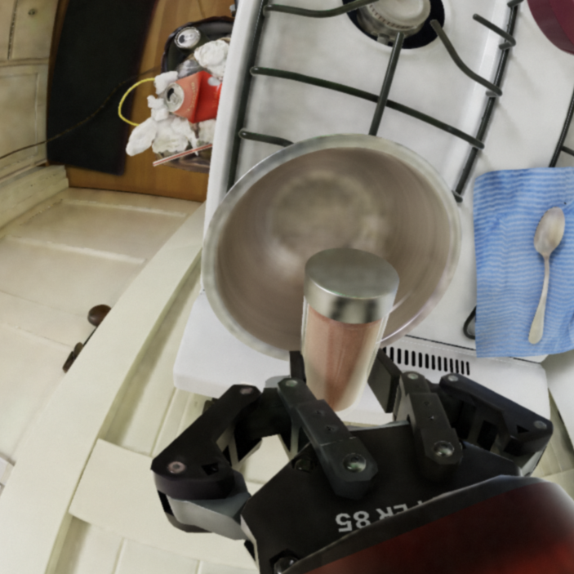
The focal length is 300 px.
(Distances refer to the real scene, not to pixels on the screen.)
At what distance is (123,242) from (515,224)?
0.97 m

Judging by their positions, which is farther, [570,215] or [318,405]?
[570,215]

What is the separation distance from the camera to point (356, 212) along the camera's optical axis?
0.26 meters

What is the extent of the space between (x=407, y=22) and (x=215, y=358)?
388 mm

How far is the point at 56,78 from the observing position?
838 millimetres

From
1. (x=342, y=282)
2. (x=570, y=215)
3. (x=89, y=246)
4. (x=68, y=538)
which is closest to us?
(x=342, y=282)

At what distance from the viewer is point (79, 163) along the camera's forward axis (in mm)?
1094

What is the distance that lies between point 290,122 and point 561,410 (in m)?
0.67

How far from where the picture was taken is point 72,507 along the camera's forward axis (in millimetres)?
184

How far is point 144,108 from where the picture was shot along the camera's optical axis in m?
0.98

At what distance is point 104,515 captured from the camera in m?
0.19

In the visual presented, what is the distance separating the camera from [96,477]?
0.729 feet

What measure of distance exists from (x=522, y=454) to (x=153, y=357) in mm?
439

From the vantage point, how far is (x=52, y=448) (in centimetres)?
22.4

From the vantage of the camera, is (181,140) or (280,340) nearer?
(280,340)

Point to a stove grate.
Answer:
(251, 70)

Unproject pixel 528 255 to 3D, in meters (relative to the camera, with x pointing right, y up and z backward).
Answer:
(0.278, 0.041, -0.260)

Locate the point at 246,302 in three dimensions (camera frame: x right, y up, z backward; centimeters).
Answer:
(-3.2, -1.2, -23.4)
